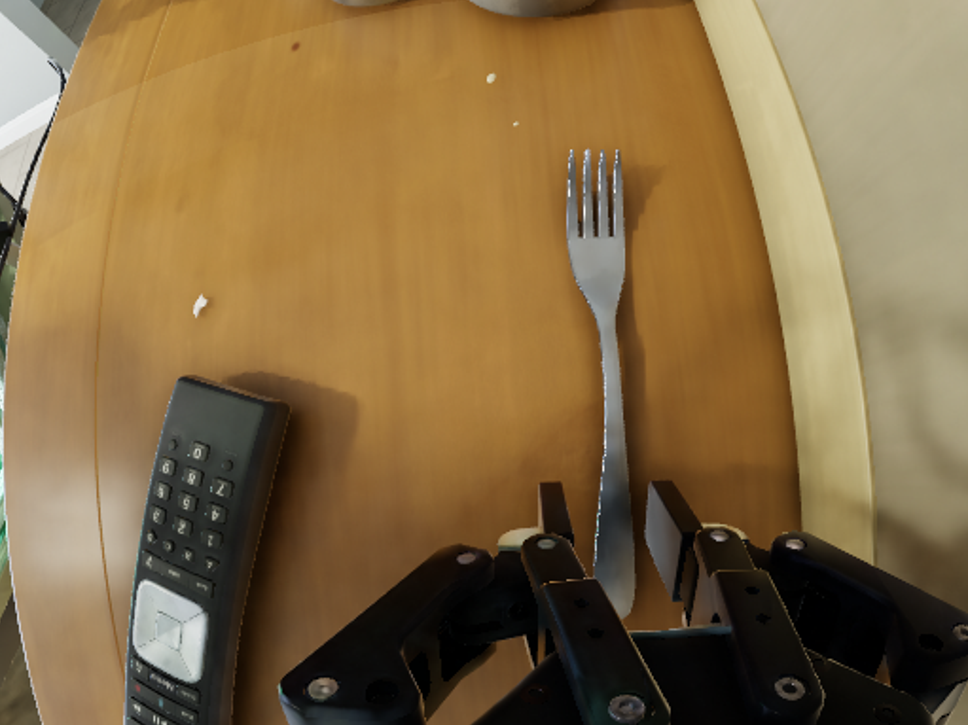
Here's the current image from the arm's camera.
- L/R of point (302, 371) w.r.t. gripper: Left.
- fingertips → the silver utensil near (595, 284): 0.08 metres.
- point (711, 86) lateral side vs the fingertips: Right.
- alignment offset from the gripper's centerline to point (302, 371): Left 0.11 metres; up 0.04 metres.
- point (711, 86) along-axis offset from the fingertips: 0.09 metres.
